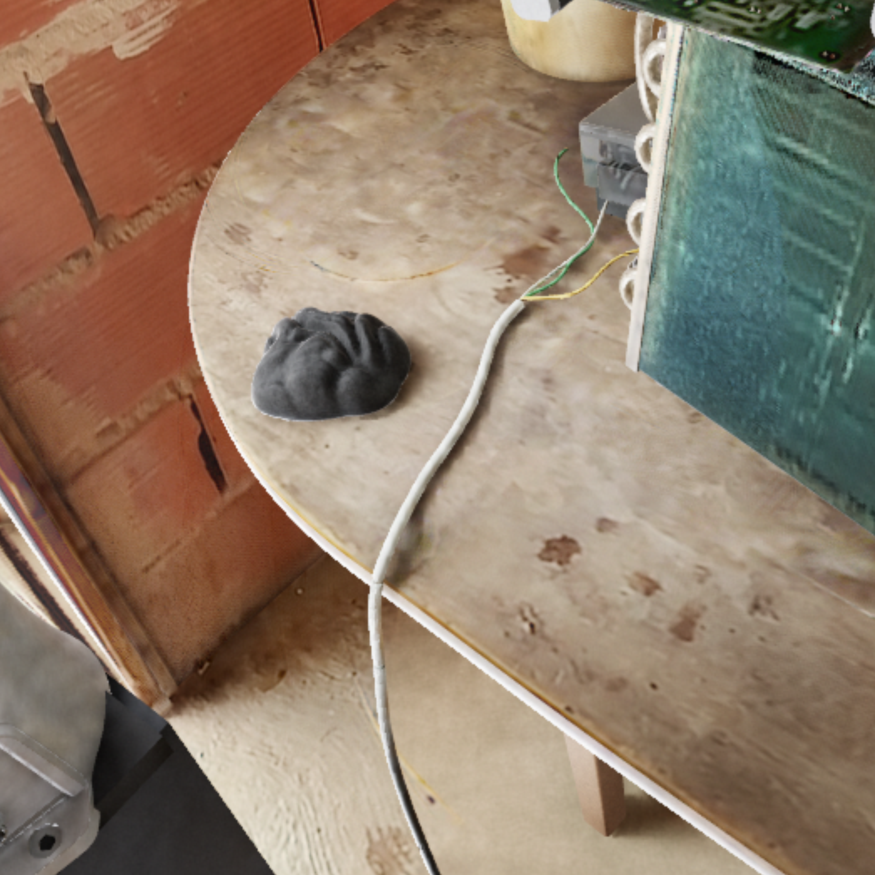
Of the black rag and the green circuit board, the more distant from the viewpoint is the black rag.
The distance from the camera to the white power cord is 0.749 meters.
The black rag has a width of 0.095 meters.
